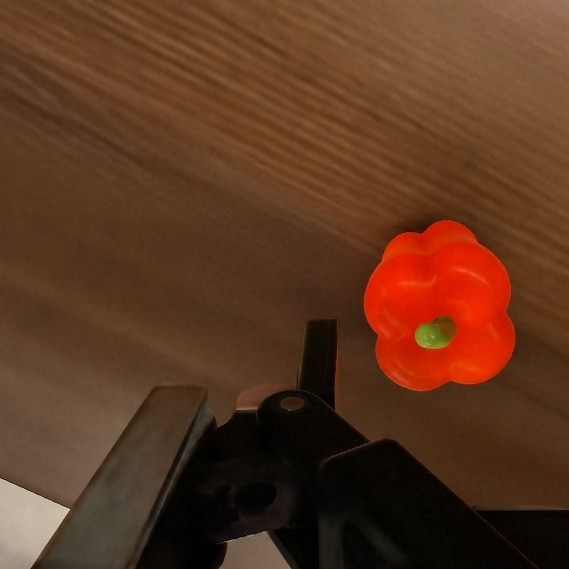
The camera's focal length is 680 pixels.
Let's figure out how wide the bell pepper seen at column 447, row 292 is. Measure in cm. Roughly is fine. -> 4 cm
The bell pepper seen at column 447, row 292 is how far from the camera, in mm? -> 205 mm
